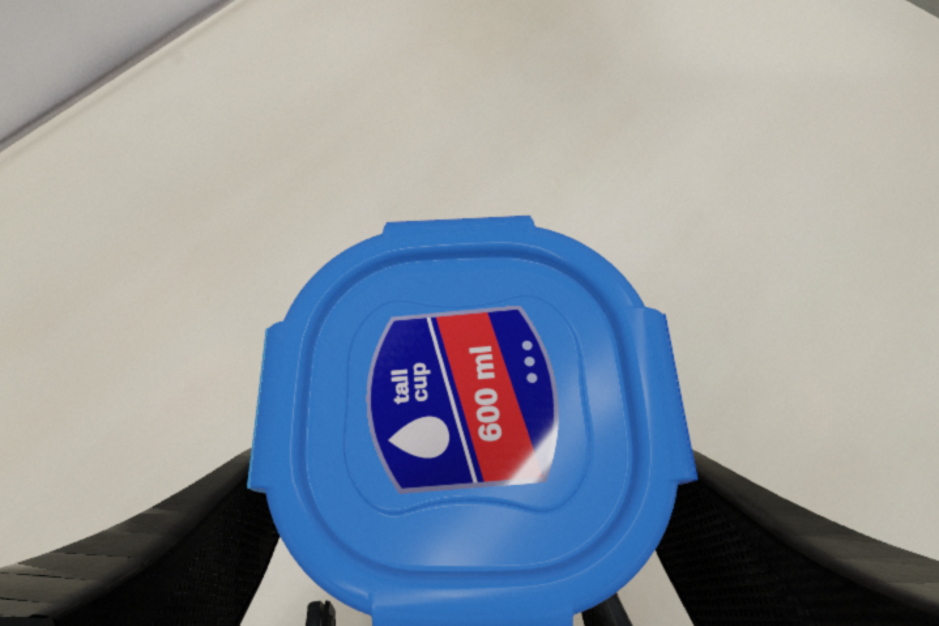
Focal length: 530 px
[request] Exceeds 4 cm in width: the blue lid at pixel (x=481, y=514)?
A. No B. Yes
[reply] B
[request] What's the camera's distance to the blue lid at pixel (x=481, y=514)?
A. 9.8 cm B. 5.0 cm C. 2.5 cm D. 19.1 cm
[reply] A
